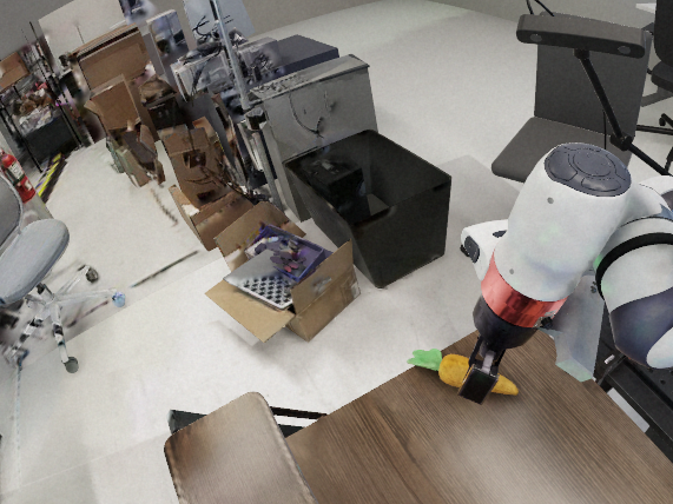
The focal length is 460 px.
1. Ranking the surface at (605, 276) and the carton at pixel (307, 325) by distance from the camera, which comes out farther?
the carton at pixel (307, 325)
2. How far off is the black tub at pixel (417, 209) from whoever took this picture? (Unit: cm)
156.8 centimeters
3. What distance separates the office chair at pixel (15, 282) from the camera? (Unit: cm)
158.3 centimeters
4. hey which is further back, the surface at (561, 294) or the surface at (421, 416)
the surface at (421, 416)
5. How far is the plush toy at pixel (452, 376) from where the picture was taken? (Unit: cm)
57.8 centimeters
